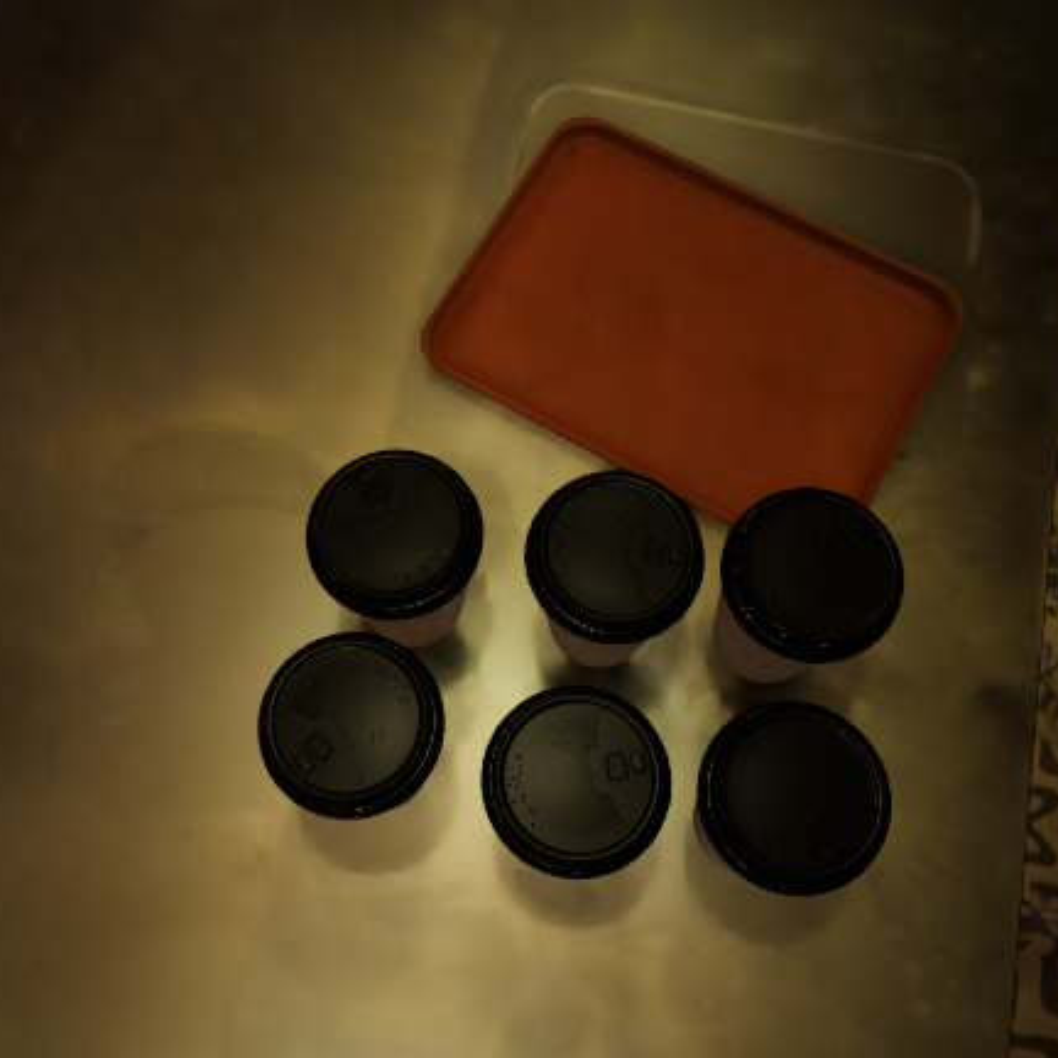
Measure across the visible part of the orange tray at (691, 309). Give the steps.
Physical span ≈ 30.5 cm
Opposite edges: (490, 225), (903, 438)
Span in the image = √((903 - 490)² + (438 - 225)²) = 465 px
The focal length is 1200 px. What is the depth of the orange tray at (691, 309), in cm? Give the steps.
Distance = focal length × physical span / span in the image = 1200 × 30.5 / 465 = 78.7 cm
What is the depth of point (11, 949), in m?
0.685
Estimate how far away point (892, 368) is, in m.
0.788
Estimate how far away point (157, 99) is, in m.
0.869
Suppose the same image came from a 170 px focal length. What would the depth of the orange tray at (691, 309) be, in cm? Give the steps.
Distance = focal length × physical span / span in the image = 170 × 30.5 / 465 = 11.2 cm
